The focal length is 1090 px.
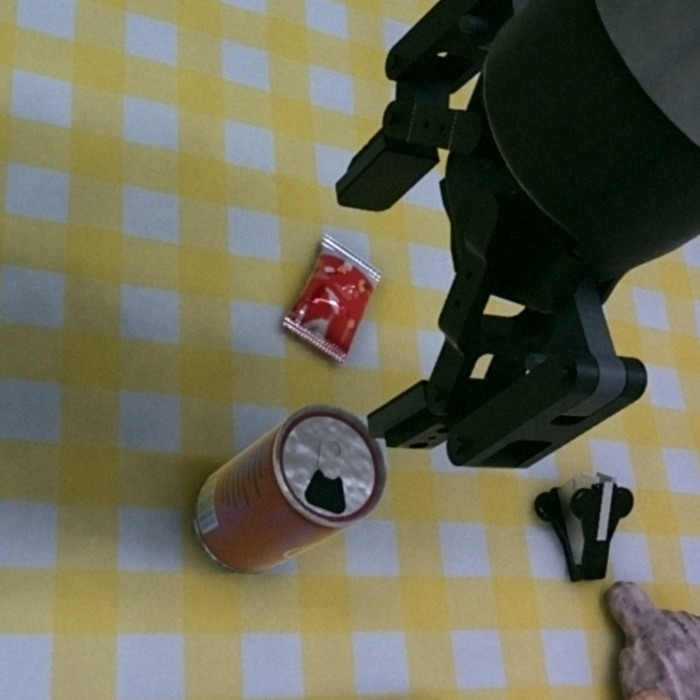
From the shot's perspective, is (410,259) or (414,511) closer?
(414,511)

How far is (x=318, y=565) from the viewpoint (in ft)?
1.669

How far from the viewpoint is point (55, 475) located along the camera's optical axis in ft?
1.518

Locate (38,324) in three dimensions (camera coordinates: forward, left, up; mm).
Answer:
(485, 139, 11)

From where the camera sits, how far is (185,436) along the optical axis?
500mm

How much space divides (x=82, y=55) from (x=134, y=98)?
0.034m

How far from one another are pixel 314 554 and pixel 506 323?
0.735 feet

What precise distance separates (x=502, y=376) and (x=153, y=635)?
0.699ft

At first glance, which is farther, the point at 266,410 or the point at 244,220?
the point at 244,220

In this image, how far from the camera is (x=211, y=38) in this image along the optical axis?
604 mm

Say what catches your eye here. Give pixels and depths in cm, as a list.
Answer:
- red candy wrapper (329, 292): 55.1 cm
- red drink can (274, 519): 43.0 cm
- black staple remover (579, 507): 56.0 cm

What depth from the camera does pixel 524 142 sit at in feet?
0.853

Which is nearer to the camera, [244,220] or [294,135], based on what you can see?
[244,220]

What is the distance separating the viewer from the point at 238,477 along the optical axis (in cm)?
44.7

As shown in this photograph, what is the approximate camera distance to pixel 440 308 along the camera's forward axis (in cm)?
61.2

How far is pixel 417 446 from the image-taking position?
0.354 metres

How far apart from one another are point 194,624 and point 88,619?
4.6cm

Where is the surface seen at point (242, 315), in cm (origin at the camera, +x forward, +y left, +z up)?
(54.3, 5.3, 1.7)
